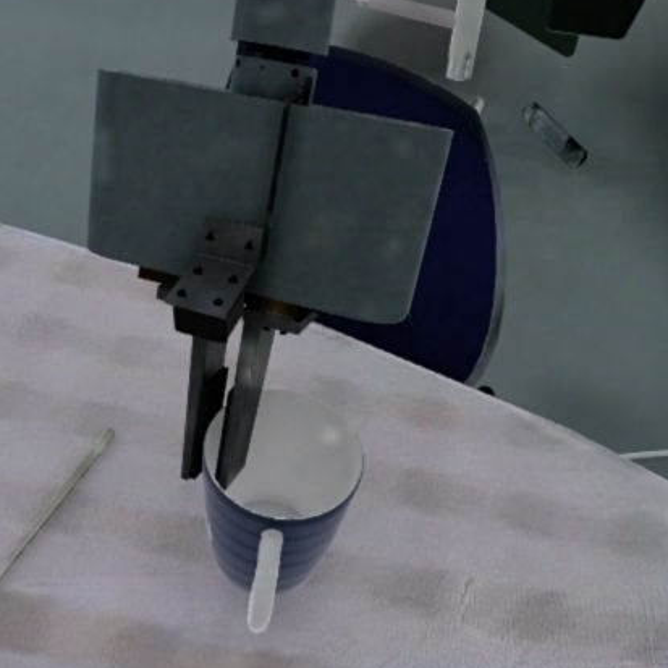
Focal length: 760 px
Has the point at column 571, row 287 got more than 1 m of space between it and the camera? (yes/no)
Yes.

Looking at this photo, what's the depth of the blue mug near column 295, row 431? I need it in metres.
0.412 m.

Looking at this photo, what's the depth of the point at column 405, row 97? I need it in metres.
0.801 m.

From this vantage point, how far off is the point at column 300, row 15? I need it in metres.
0.298 m.

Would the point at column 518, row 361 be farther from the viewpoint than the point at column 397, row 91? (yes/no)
Yes.

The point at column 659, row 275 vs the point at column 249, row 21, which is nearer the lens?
The point at column 249, row 21.

